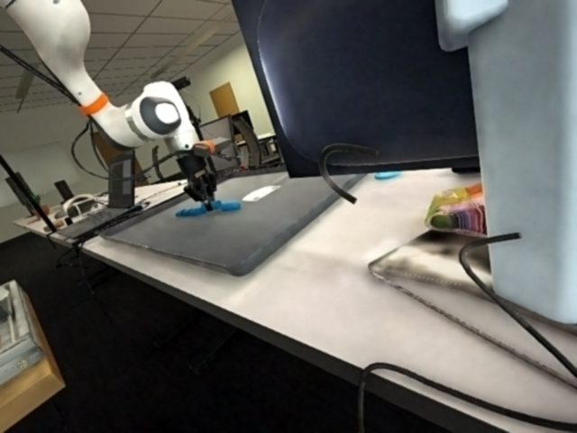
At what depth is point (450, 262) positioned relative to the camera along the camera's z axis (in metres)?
0.300

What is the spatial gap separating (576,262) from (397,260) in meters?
0.166

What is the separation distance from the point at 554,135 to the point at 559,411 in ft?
0.545

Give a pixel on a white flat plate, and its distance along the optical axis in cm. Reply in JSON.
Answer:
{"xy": [255, 195], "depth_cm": 85.8}

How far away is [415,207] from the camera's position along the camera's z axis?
466 mm

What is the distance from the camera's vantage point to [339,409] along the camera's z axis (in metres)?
0.859

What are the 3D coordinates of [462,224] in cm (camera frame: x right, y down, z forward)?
(20.1, 0.9, 30.9)

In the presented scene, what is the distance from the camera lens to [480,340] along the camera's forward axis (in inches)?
8.55

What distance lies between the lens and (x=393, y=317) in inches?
10.37

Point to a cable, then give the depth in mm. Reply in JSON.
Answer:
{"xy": [502, 409], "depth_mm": 168}

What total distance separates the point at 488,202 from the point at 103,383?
170.6 cm

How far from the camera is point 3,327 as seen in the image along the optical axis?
45.5cm

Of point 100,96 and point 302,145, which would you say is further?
point 100,96

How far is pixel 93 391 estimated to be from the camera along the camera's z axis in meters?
1.252

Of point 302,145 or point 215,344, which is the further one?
point 215,344

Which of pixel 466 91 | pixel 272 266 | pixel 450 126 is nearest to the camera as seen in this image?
pixel 466 91

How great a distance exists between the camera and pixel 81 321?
191.1 centimetres

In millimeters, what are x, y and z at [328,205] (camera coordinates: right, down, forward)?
(87, -24, 575)

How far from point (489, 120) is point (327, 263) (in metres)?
0.259
